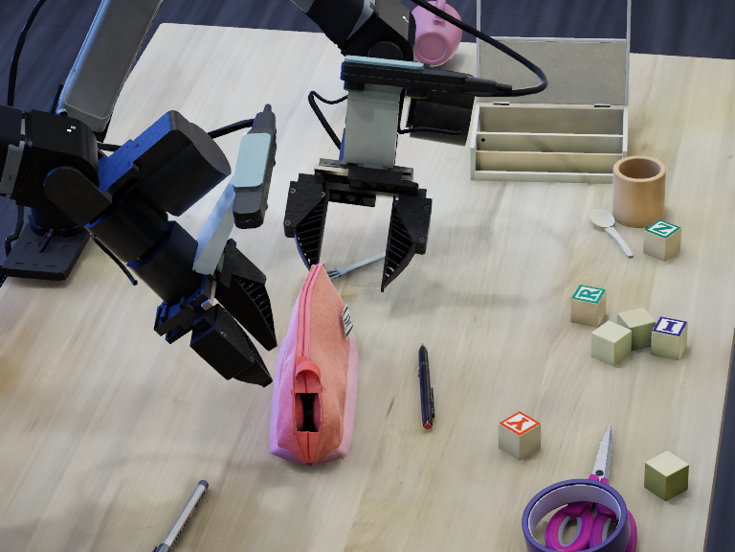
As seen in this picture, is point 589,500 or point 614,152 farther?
point 614,152

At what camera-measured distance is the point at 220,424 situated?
2368 mm

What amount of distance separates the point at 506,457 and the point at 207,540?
296 millimetres

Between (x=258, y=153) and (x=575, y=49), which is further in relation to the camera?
(x=575, y=49)

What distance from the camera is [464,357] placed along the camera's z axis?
245.1cm

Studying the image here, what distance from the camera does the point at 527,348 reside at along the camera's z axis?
2.462 meters

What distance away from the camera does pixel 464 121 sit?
253.6 centimetres

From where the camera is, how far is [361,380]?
242.2 centimetres

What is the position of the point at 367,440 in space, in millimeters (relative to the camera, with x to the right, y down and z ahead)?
(0, 155, 2338)

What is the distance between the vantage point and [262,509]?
2252 mm

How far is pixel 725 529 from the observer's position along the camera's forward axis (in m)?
3.655

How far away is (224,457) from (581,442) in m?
0.335

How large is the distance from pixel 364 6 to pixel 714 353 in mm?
489

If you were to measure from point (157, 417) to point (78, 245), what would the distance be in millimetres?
307

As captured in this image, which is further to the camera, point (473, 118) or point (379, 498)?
point (473, 118)

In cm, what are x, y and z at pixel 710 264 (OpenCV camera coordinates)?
(35.8, -1.1, 258.3)

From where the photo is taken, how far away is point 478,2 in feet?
9.106
